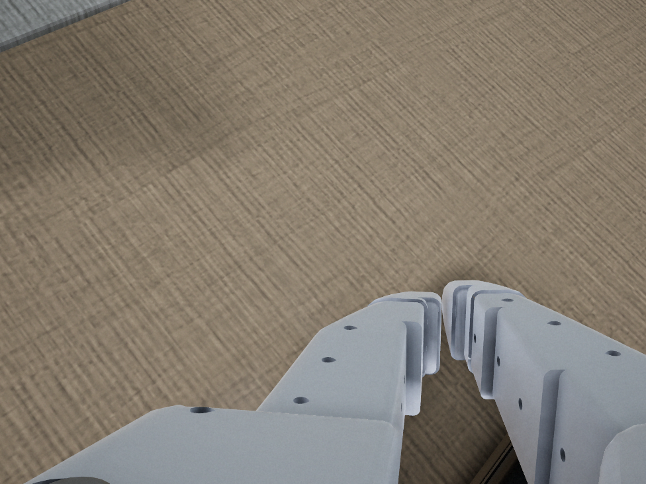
**Is the spot at pixel [286, 377] nearer to the camera than the spot at pixel [159, 270], or the other way round?**
the spot at pixel [286, 377]

**Is the spot at pixel [315, 313] nearer to the camera than the spot at pixel [385, 139], or the other way round?**
the spot at pixel [315, 313]

**Camera-to-spot at pixel [343, 18] range? Report lengths in cm. Roughly is fine. Say it as you would aloud.**
nineteen centimetres

**Roughly how far is the spot at pixel [343, 18] from the spot at pixel [385, 139] in the actual scene? Report lengths in cm. Roughly is fine. Say it as you would aloud.**
four centimetres

**The spot at pixel [484, 182] — depth? Report lengths in cm. Roughly is fine. Say it as you would aloud.**
seventeen centimetres

**Compute the norm of the vector from the spot at pixel [484, 182] to the spot at pixel [377, 10]. Report lengths in cm. Roughly is fine. Say it as you would aloud.**
six centimetres

**What's the 3D distance the spot at pixel [315, 313] to the spot at pixel [286, 377]? Report lengths in cm. Roughly is fine. Say it as you would aloud.**
seven centimetres

